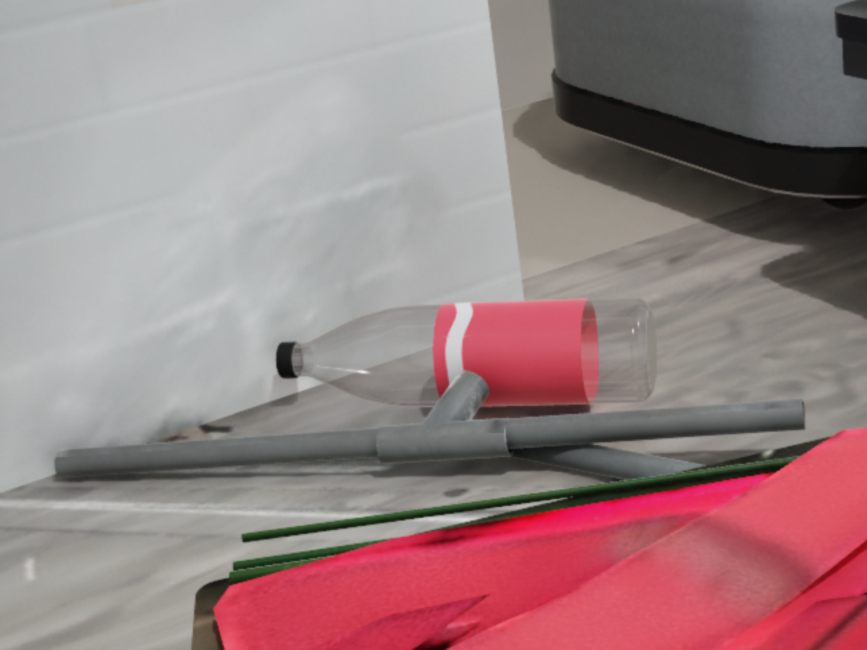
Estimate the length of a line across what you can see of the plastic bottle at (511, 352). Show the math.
Real size ≈ 30.5 cm
Endpoints: (291, 359), (656, 349)
Size in pixels = sqrt((656 - 291)^2 + (359 - 349)^2) = 365 px
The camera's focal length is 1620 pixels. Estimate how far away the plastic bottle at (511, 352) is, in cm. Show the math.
Distance from the camera = focal length * real size / size in pixels = 1620 * 30.5 / 365 = 135.4 cm
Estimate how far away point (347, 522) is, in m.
0.680
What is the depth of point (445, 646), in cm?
58.3
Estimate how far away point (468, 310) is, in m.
1.297
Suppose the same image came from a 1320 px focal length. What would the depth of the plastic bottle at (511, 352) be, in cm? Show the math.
Distance from the camera = focal length * real size / size in pixels = 1320 * 30.5 / 365 = 110.3 cm
